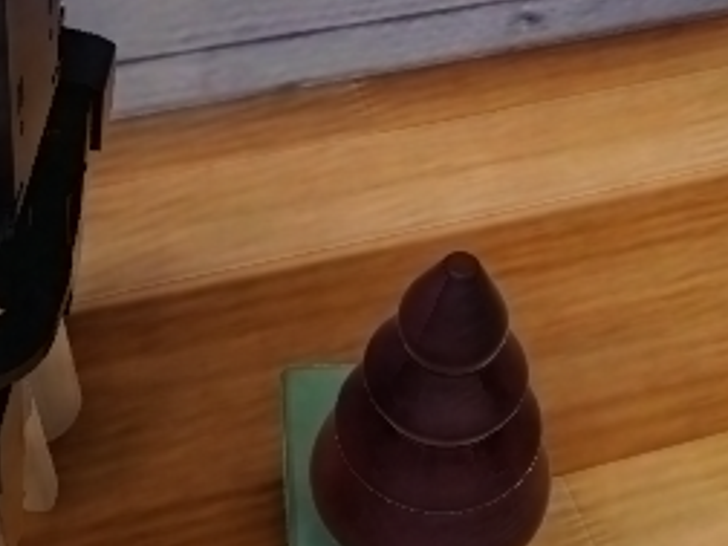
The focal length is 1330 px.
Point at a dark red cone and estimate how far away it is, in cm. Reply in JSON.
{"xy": [452, 394], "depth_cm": 16.0}
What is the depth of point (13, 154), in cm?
15.0
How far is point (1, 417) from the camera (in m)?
0.157
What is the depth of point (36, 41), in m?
0.152
